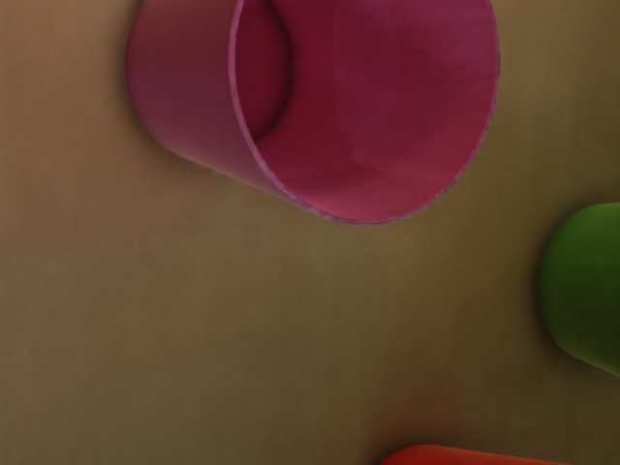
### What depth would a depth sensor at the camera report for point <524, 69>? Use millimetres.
445

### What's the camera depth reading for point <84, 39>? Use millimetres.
364

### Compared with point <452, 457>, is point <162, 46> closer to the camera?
Yes.

